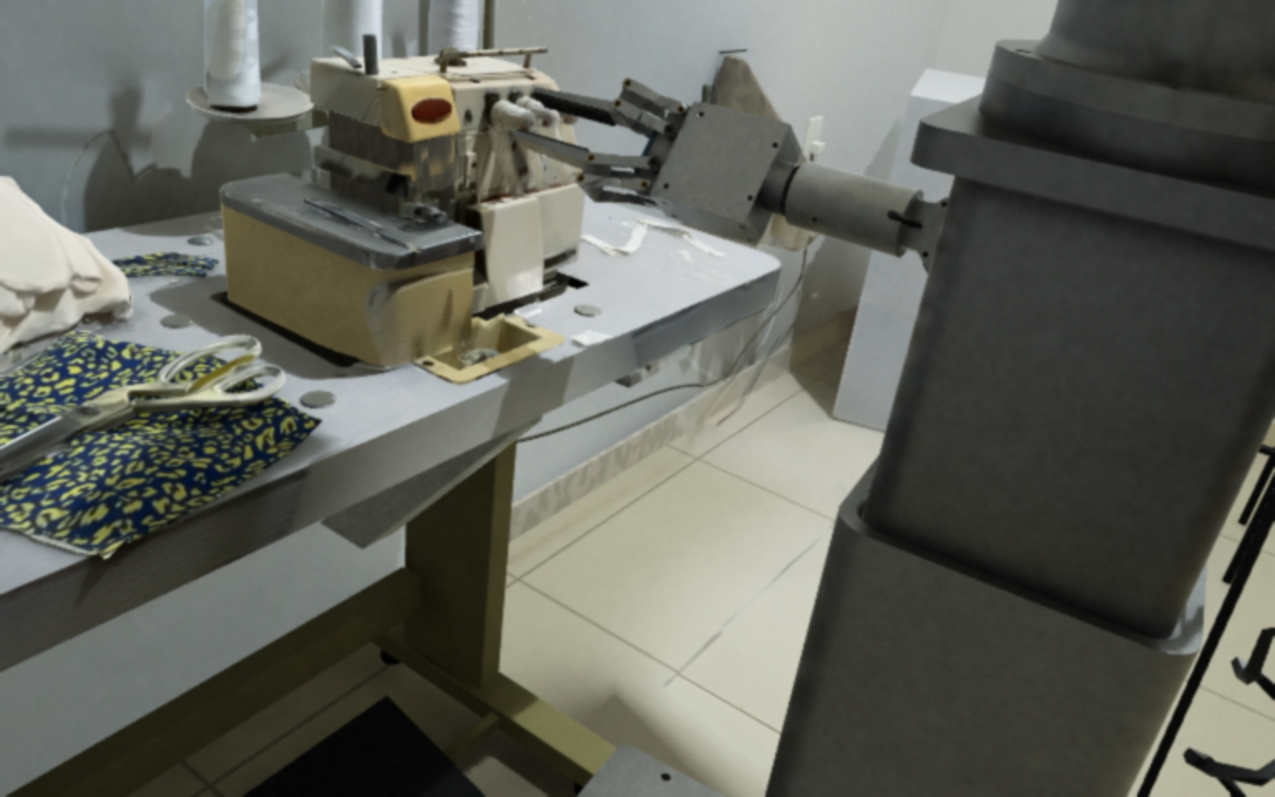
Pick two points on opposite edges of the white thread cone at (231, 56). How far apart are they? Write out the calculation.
Actual span: about 4.9 cm
Edge pixels: (204, 56), (258, 56)
Span in the image = 258 - 204 = 54 px
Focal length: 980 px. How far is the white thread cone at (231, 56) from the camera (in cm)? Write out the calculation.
Distance = focal length * actual span / span in the image = 980 * 4.9 / 54 = 88.9 cm
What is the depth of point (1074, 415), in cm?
34.9
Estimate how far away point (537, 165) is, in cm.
92.4
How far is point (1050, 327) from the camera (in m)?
0.343
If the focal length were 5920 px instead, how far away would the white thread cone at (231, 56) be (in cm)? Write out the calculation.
Distance = focal length * actual span / span in the image = 5920 * 4.9 / 54 = 537.2 cm
